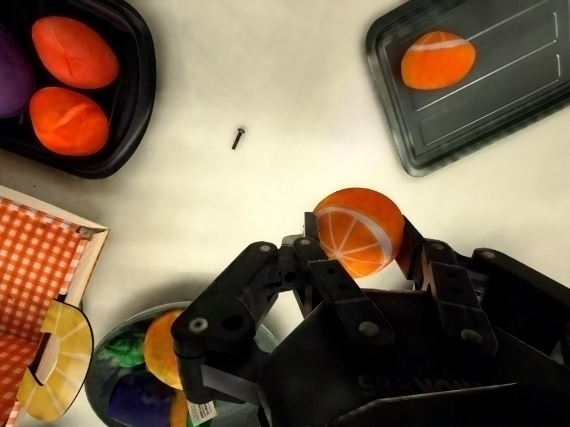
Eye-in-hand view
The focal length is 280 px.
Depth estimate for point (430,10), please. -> approx. 26.3 cm
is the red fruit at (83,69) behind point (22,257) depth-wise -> no
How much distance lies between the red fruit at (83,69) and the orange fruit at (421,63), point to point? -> approx. 27.3 cm
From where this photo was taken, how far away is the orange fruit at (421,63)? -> approx. 23.3 cm
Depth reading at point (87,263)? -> approx. 23.2 cm
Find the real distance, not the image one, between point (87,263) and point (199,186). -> approx. 12.3 cm
